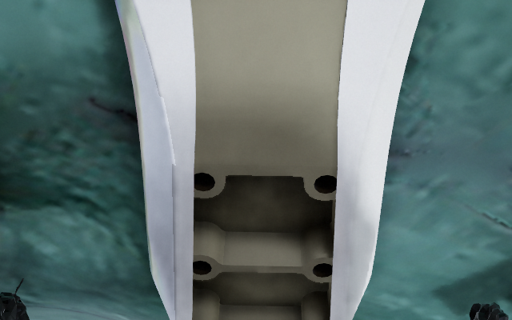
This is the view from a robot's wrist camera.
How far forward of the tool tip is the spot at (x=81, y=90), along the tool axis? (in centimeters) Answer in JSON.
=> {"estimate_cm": 1.7}
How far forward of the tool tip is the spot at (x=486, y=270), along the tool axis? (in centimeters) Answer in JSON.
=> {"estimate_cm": 3.6}
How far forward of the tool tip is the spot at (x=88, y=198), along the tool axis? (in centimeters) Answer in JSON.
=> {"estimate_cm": 2.8}
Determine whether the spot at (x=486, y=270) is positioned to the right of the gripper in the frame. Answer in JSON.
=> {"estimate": true}
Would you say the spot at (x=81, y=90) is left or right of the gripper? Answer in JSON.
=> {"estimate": "left"}
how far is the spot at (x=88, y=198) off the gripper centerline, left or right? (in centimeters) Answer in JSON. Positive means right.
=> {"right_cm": -3.4}
